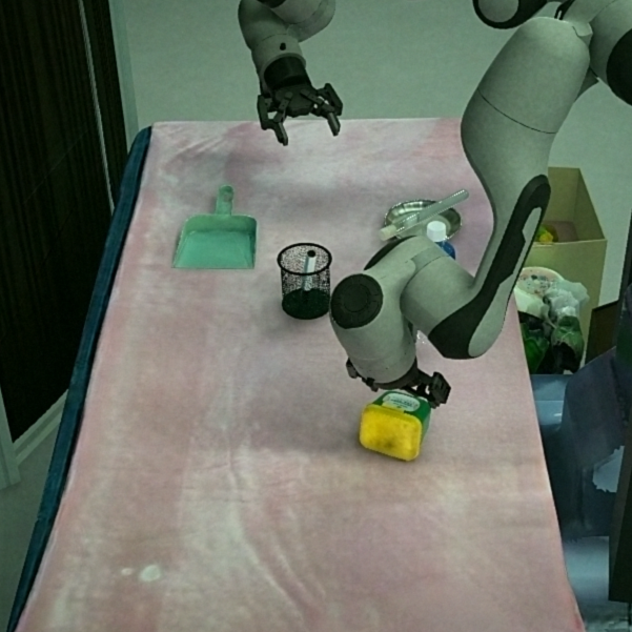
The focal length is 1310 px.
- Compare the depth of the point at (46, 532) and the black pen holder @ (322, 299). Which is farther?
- the black pen holder @ (322, 299)
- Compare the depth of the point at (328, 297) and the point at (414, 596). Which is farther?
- the point at (328, 297)
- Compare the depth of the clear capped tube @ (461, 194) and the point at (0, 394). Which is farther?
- the point at (0, 394)
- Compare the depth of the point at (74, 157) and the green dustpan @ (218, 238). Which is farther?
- the point at (74, 157)
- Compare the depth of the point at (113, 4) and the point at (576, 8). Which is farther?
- the point at (113, 4)
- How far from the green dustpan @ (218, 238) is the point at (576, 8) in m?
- approximately 0.95m
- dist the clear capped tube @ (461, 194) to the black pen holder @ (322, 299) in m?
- approximately 0.37m
